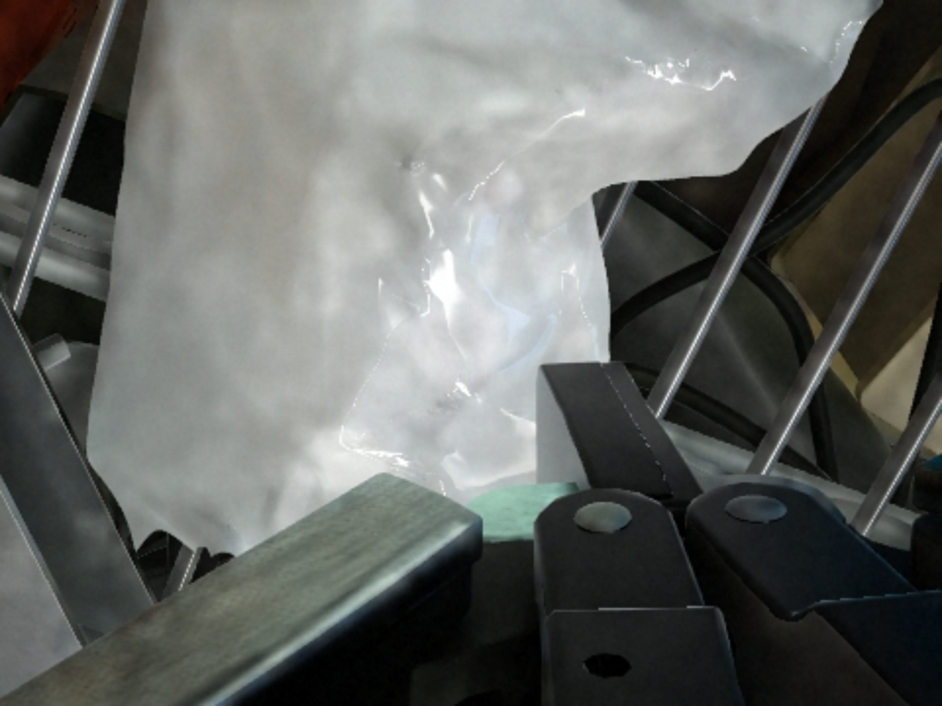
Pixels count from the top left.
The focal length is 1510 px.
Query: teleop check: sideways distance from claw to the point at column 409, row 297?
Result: 16 mm to the left
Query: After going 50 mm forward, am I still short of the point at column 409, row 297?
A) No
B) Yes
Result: A
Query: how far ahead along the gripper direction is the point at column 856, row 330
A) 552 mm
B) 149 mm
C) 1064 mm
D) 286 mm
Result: D
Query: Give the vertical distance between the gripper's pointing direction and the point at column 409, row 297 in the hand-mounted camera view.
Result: 6 mm up
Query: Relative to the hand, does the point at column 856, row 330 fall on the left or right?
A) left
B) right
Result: B
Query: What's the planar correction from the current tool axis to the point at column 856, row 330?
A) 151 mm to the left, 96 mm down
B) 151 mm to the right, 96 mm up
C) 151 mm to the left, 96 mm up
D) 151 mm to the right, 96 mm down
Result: D
